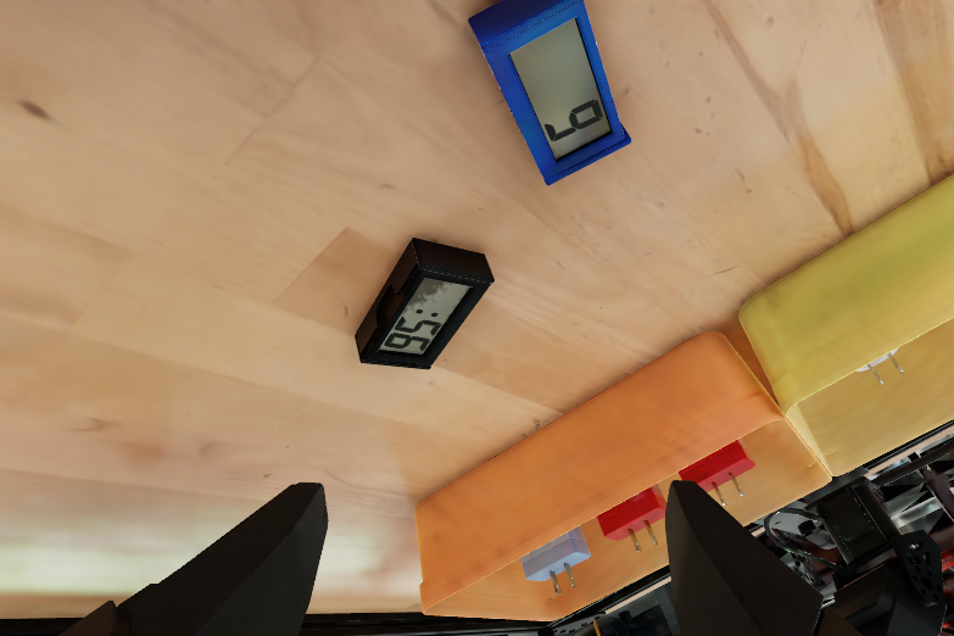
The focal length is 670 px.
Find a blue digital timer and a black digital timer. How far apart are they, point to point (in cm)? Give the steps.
Blue digital timer: at (550, 67), depth ≈ 20.3 cm
Black digital timer: at (418, 335), depth ≈ 28.5 cm
Difference across the image ≈ 9.7 cm
Depth difference = 28.5 − 20.3 = 8.2 cm
Total distance = √(difference across the image² + depth difference²) = √(9.7² + 8.2²) = 12.7 cm
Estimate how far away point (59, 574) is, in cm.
37.2
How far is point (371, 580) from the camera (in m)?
0.536
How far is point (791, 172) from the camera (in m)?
0.301
